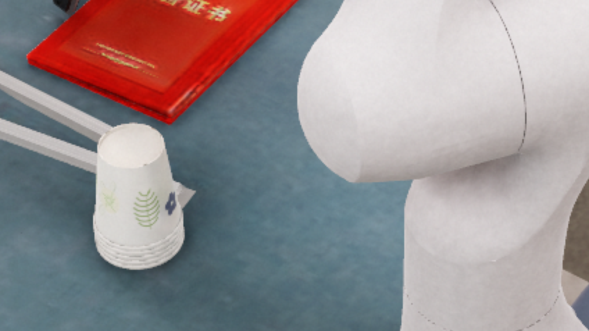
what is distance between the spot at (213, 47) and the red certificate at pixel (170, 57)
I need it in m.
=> 0.04
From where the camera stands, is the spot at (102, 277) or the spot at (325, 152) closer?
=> spot at (325, 152)
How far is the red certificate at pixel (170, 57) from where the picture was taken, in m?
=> 2.01
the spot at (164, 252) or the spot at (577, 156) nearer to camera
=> spot at (577, 156)
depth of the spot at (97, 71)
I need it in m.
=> 2.00
